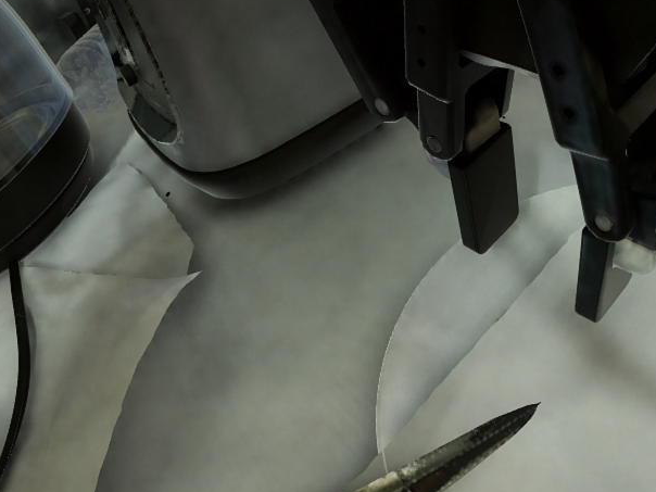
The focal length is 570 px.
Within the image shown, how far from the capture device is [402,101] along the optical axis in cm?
15.1

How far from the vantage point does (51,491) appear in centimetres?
17.3

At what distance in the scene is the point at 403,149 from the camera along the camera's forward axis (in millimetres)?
276

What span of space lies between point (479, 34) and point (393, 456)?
0.114 metres

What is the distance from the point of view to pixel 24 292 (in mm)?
293

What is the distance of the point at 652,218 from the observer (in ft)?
0.350

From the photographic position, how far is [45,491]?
176 millimetres

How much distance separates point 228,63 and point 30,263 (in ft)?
0.600

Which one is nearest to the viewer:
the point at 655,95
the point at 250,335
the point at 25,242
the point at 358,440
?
the point at 655,95

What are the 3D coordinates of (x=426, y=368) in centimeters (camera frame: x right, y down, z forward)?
(3.1, 3.9, 17.6)

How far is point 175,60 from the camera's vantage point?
0.225m

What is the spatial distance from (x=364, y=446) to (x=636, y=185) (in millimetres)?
119

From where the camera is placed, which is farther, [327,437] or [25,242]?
[25,242]

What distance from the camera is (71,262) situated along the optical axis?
299 millimetres

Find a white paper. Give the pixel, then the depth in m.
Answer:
[111,294], 0.242 m

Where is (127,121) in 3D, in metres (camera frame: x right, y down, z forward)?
(-0.151, -0.094, 0.405)

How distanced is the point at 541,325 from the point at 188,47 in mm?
173

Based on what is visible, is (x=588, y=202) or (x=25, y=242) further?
(x=25, y=242)
